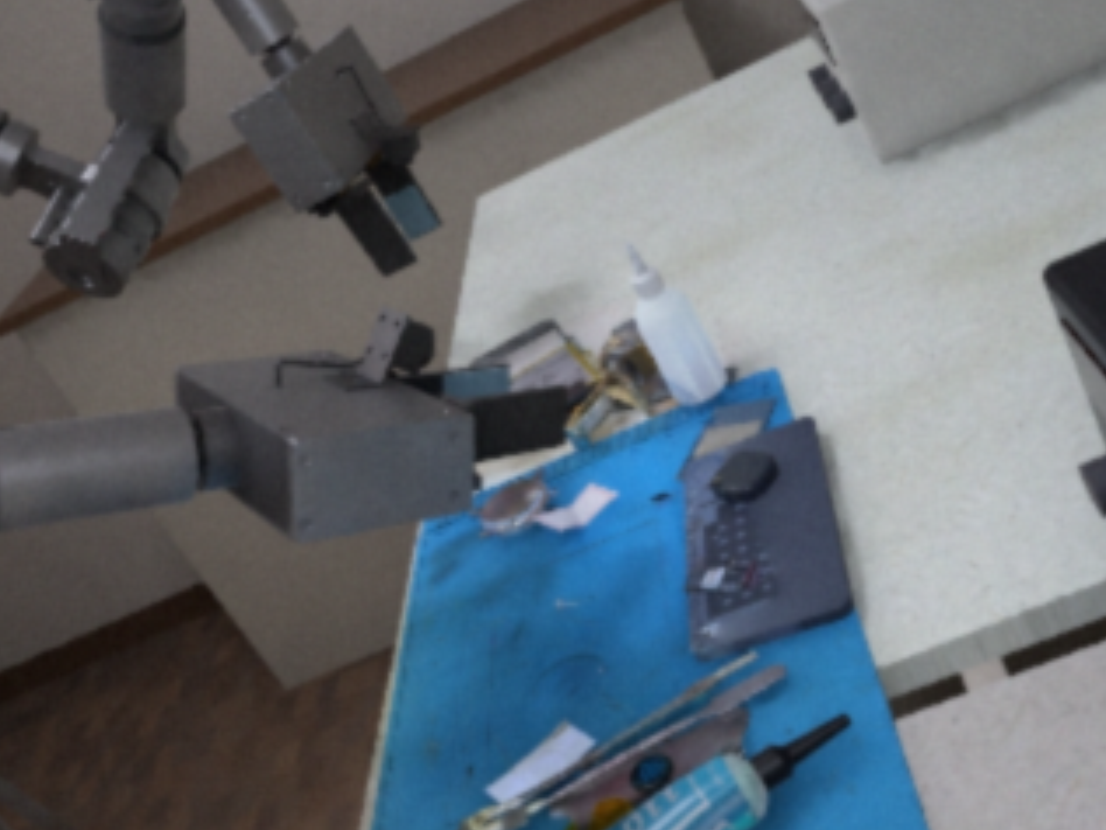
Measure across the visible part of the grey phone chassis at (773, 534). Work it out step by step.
Actual span: about 8.0 cm
Edge pixels: (686, 554), (837, 521)
Span in pixels = sqrt((837 - 686)^2 + (554 - 521)^2) = 155 px
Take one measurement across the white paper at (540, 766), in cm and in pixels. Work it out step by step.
Actual span: about 4.8 cm
Edge pixels: (499, 801), (582, 732)
Span in pixels = sqrt((582 - 499)^2 + (801 - 732)^2) = 108 px
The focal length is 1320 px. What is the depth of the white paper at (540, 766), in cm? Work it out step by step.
Distance = focal length * actual span / span in pixels = 1320 * 4.8 / 108 = 58.7 cm
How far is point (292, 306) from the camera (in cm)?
216.5
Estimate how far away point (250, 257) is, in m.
2.128
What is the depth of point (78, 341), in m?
2.190
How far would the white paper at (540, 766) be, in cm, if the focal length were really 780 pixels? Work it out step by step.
Distance = focal length * actual span / span in pixels = 780 * 4.8 / 108 = 34.7 cm
